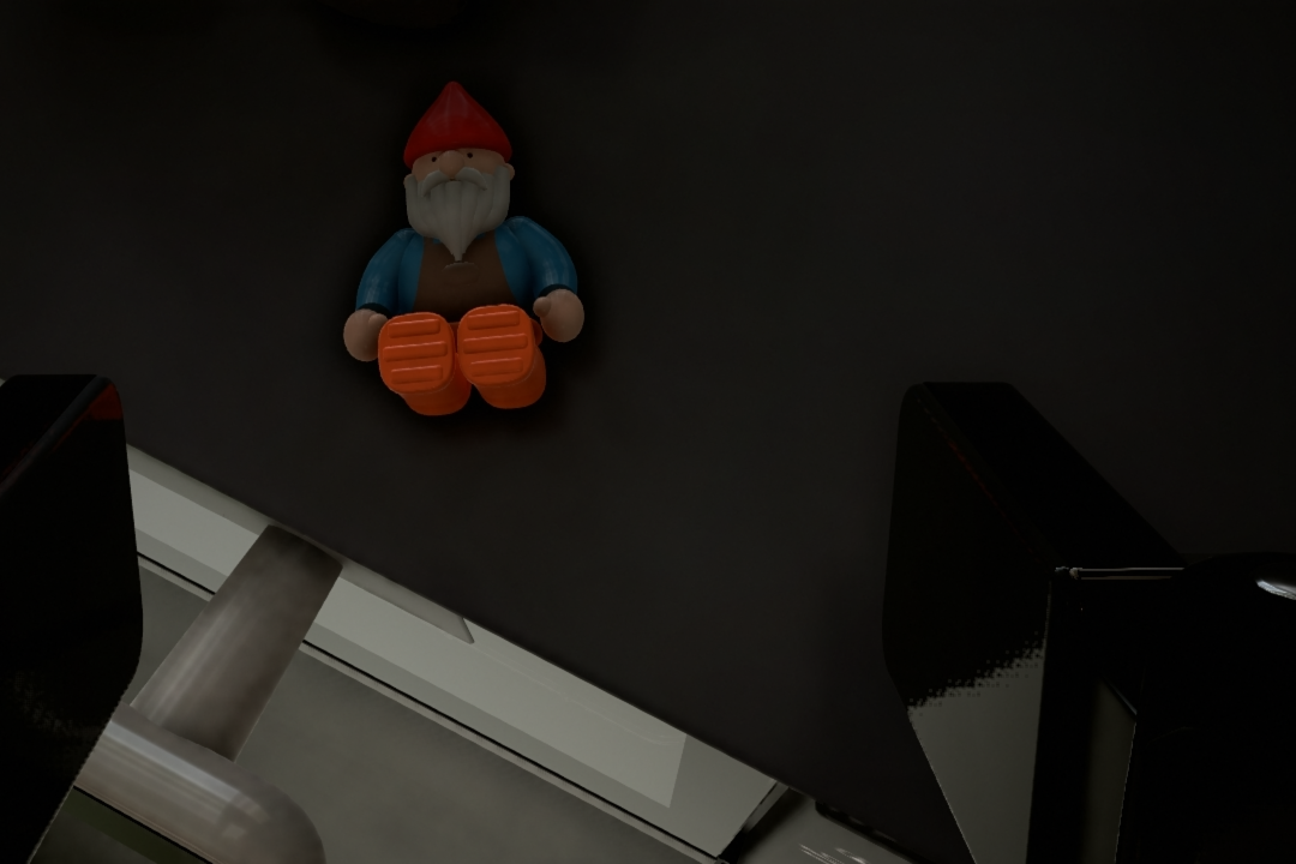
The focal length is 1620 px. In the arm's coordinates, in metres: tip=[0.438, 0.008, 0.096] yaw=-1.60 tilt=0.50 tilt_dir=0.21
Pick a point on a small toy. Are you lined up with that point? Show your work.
Small toy: at (450, 336)
Going straight down, the gripper lands at: (587, 573)
Offset right in the picture: about -0.012 m
Offset up in the picture: about 0.022 m
Picture right, in the arm's axes = (cos(yaw), sin(yaw)) = (cos(-1.60), sin(-1.60)) = (-0.029, -1.000)
Picture up, in the arm's axes = (-sin(yaw), cos(yaw)) = (1.000, -0.029)
Move = offset right * picture right + offset up * picture up = -0.012 * (-0.029, -1.000) + 0.022 * (1.000, -0.029) = (0.022, 0.011) m
Goal = tip + move = (0.438, 0.008) + (0.022, 0.011) = (0.460, 0.019) m
Length of the move = sqrt(0.022^2 + 0.011^2) = 0.025 m
Lined up (within 0.02 m)? 0.025 >= 0.02, so no
